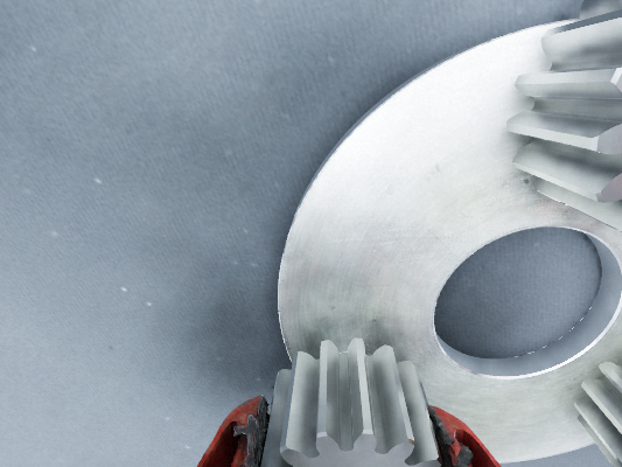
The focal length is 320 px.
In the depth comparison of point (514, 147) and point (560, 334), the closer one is point (514, 147).
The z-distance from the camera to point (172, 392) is 12 cm.
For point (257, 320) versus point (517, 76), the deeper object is point (257, 320).
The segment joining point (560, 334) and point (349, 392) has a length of 7 cm.
